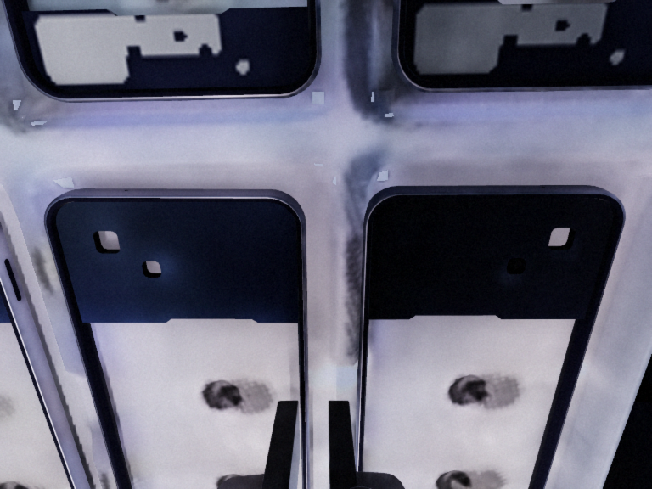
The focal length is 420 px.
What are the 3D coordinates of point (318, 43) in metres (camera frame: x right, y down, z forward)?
(-0.002, -0.049, 0.101)

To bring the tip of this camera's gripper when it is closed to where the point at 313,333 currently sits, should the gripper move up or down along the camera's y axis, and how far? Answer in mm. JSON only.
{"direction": "up", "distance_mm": 30}

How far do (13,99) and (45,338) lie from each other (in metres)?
0.08

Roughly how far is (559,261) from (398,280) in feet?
0.16

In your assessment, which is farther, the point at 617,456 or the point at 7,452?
the point at 617,456

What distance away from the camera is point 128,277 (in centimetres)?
12.9

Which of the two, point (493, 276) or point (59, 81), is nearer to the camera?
point (59, 81)

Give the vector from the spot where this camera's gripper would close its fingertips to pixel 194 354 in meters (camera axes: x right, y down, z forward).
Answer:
(-0.043, -0.022, 0.008)

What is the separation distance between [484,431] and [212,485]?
4.47 inches

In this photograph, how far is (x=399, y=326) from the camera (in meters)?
0.14

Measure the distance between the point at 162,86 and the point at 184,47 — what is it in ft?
0.04

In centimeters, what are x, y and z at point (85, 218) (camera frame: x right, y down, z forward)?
(-7.0, -0.8, 12.1)

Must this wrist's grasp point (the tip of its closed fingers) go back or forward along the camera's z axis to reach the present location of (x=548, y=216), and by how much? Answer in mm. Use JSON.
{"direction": "back", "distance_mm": 18}

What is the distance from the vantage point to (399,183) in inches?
4.85

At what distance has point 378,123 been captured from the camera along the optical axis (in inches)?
4.27

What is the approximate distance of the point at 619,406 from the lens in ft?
0.45

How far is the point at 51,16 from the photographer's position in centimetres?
10.2

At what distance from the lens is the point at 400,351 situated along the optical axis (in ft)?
0.48

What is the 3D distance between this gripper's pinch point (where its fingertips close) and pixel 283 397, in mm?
21

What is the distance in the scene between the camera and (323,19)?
0.11 metres

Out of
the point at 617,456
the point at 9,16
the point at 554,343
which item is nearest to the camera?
the point at 9,16

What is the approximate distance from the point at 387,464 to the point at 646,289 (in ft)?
0.37

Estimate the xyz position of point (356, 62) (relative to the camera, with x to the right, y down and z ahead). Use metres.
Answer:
(0.007, -0.045, 0.103)

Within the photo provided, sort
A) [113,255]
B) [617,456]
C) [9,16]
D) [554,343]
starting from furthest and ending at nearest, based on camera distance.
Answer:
[617,456] → [554,343] → [113,255] → [9,16]

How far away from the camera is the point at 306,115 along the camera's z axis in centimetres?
11.2

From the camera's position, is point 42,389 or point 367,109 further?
point 42,389

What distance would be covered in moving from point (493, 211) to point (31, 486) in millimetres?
208
